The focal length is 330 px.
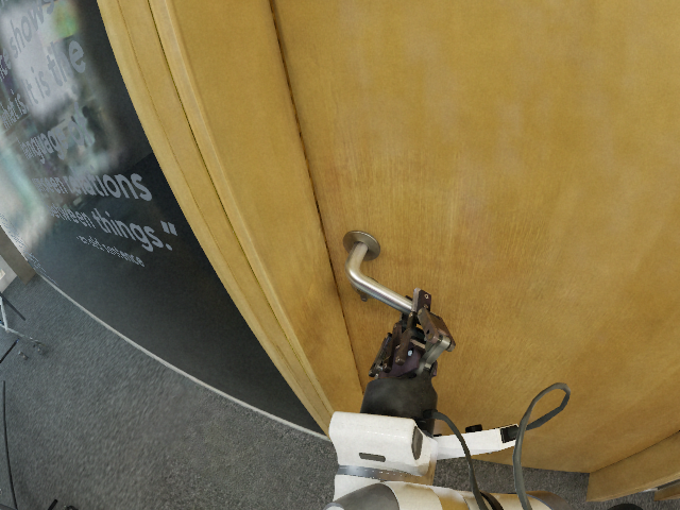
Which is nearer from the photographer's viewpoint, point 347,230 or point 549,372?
point 347,230

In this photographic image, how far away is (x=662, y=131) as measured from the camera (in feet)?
0.54

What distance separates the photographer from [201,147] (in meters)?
0.22

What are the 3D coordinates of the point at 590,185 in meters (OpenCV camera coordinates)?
(0.230, -0.064, 0.234)

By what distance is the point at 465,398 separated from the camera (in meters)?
0.62

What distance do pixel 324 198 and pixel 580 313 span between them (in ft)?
1.19

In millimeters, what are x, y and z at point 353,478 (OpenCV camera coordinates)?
(11, 181, 223)

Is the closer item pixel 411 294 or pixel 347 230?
pixel 347 230

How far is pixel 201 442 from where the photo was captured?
115.6cm

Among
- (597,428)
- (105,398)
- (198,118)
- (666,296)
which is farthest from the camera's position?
(105,398)

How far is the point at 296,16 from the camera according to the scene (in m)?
0.23

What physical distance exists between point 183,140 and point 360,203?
8.02 inches

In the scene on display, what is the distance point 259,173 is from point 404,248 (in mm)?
194

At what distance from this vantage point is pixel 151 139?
23.6 cm

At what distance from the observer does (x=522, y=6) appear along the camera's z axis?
0.16 meters

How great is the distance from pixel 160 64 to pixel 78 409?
6.580 feet

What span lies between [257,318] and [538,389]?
51.2 cm

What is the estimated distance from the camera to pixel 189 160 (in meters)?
0.24

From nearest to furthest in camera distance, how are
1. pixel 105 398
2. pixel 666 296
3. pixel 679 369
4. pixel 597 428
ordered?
pixel 666 296 → pixel 679 369 → pixel 597 428 → pixel 105 398

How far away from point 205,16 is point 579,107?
11.50 inches

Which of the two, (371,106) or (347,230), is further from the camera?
(347,230)

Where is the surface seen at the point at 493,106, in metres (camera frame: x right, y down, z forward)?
(0.127, -0.122, 0.231)

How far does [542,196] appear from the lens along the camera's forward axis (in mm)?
266
